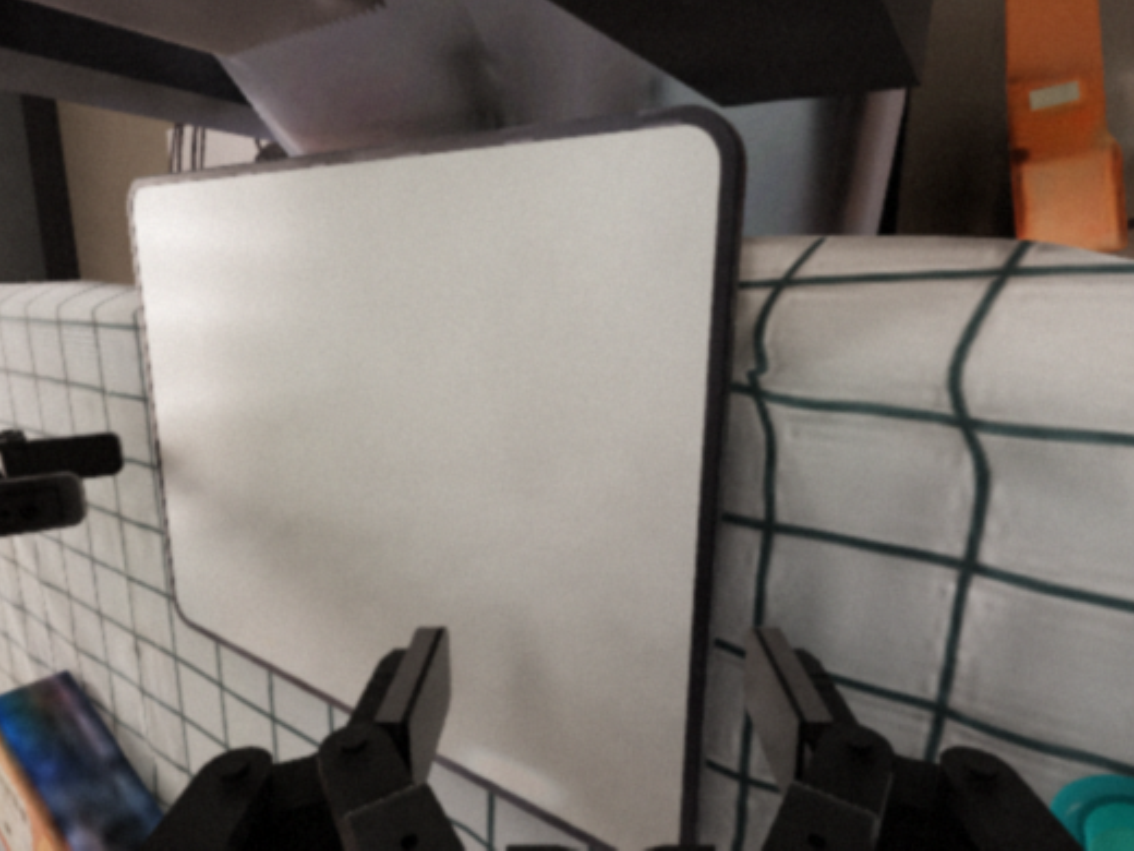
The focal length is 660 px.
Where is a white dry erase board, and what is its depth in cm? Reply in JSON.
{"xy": [430, 300], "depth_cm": 21.9}
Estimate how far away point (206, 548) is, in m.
0.327
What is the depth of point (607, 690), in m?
0.205
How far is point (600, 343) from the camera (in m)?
0.186
